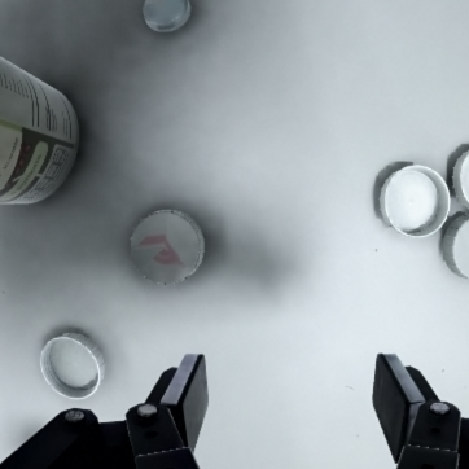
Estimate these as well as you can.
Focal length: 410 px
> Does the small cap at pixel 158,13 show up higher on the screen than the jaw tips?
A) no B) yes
B
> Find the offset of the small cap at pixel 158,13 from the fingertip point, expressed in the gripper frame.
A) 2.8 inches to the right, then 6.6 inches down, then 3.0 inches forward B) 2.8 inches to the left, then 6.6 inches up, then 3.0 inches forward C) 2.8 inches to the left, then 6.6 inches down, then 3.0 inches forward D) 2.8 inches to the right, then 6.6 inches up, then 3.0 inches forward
B
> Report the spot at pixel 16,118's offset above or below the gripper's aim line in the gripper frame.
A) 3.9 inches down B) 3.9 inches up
B
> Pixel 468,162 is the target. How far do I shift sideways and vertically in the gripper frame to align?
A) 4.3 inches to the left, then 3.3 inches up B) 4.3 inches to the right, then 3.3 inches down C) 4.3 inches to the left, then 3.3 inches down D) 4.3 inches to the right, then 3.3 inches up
D
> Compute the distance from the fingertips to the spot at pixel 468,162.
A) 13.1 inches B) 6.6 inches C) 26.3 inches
B
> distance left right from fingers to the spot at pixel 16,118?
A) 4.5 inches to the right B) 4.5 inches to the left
B
